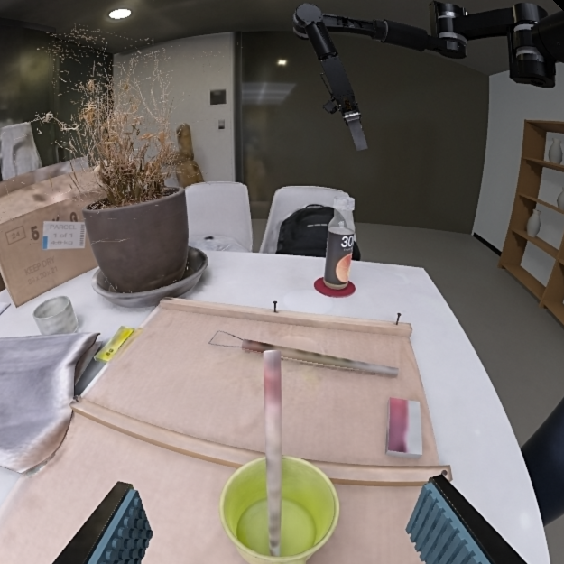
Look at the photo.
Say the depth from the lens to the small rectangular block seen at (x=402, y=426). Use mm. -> 284 millimetres or so.
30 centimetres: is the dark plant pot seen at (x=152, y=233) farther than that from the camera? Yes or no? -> Yes
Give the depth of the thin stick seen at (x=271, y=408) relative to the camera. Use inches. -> 6.6 inches or so.
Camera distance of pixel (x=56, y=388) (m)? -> Roughly 0.289 metres from the viewpoint.
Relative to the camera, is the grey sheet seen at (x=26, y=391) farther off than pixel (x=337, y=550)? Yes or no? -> Yes
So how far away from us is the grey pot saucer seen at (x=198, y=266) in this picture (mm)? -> The grey pot saucer seen at (x=198, y=266) sits about 632 millimetres away.
